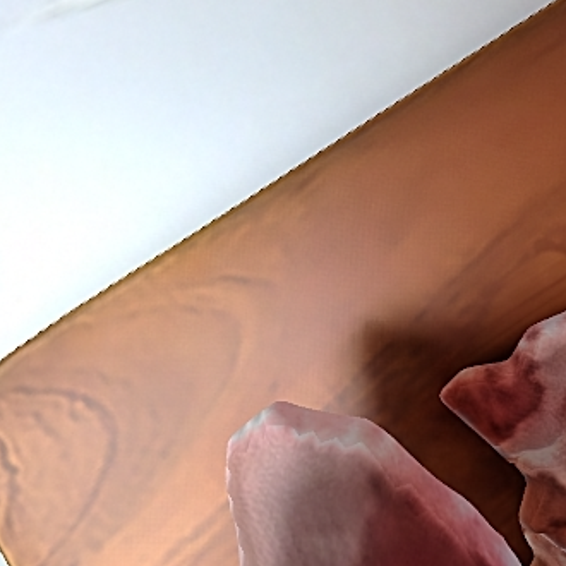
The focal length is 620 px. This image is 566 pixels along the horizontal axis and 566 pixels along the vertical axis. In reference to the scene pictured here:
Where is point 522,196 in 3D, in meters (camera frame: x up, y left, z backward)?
(0.024, -0.068, -0.165)

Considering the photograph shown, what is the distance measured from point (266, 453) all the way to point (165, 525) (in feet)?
0.262

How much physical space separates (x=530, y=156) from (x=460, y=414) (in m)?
0.074

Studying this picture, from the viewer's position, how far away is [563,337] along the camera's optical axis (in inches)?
6.10

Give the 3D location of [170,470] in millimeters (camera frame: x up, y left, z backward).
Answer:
(-50, 28, -189)

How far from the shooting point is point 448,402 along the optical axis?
16.5cm

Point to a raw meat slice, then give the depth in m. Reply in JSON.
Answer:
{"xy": [357, 535], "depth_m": 0.115}

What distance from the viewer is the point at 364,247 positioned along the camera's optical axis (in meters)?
0.176

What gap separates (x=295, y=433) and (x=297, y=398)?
59mm

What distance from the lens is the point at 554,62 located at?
0.162 metres

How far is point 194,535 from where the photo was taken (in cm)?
18.8

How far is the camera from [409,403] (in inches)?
6.86

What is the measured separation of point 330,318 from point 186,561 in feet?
0.247

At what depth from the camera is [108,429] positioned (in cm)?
19.2

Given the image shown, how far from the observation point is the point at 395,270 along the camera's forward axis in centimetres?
17.4
